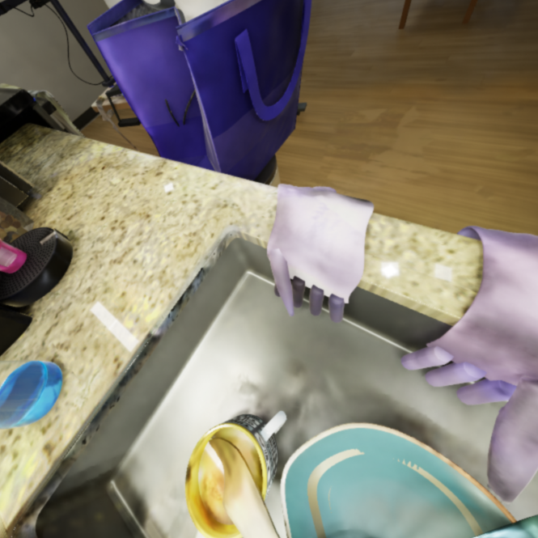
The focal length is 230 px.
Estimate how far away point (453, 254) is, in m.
0.212
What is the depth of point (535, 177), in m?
1.077
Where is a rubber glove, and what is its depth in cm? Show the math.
Location: (307, 231)
Endpoints: (267, 244), (364, 260)
Apparent size = √((364 − 267)² + (260 − 244)²) = 98 px
Actual size ≈ 10.1 cm
Depth = focal length × actual size ÷ apparent size = 230 × 10.1 ÷ 98 = 23.7 cm
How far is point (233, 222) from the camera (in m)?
0.305
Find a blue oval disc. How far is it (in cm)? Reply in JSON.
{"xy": [36, 383], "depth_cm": 23.3}
